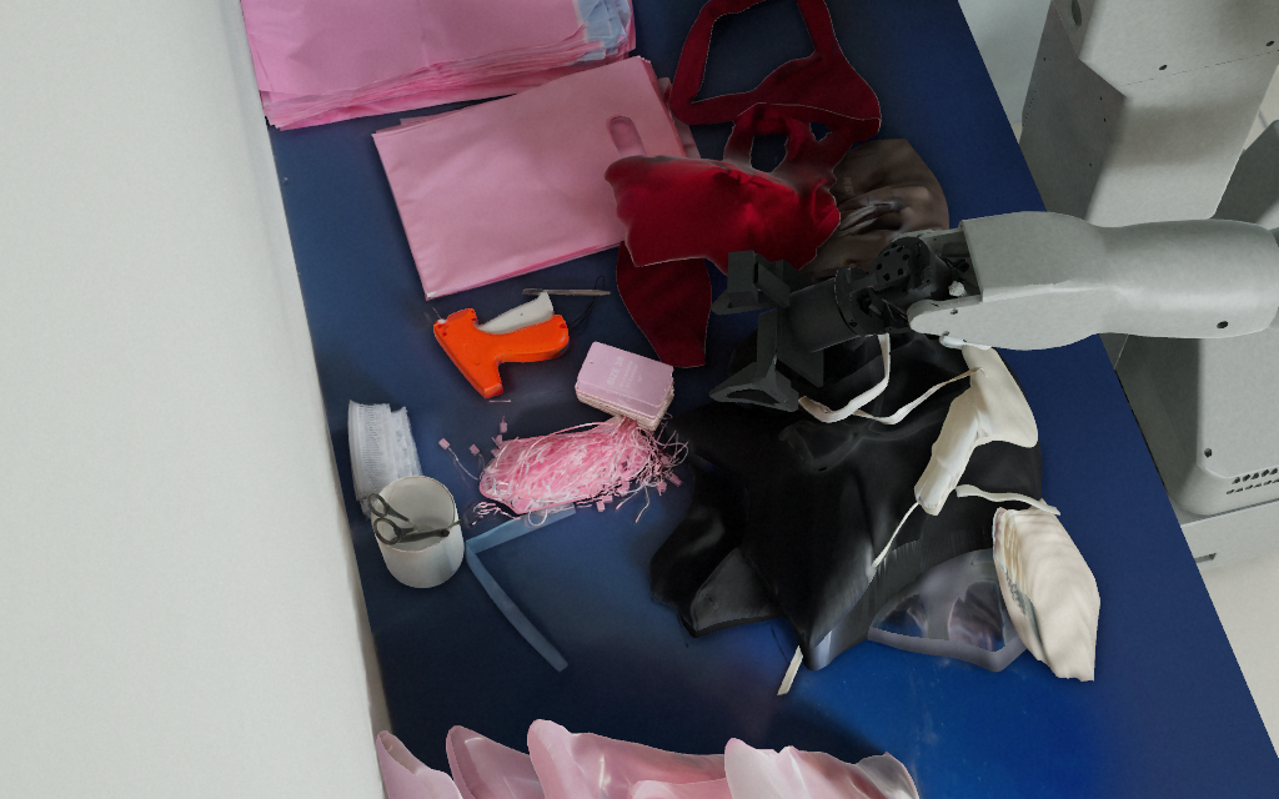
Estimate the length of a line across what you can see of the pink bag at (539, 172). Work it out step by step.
Actual span ≈ 30.2 cm
Edges: (399, 214), (673, 133)
Span in the image = sqrt((673 - 399)^2 + (214 - 133)^2) = 286 px
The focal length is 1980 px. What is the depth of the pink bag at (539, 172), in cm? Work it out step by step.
Distance = focal length * actual span / span in the image = 1980 * 30.2 / 286 = 209.1 cm
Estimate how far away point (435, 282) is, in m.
2.025
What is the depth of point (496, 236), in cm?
204.9
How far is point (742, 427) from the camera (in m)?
1.909
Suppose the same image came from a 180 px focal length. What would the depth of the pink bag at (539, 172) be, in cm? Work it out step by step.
Distance = focal length * actual span / span in the image = 180 * 30.2 / 286 = 19.0 cm
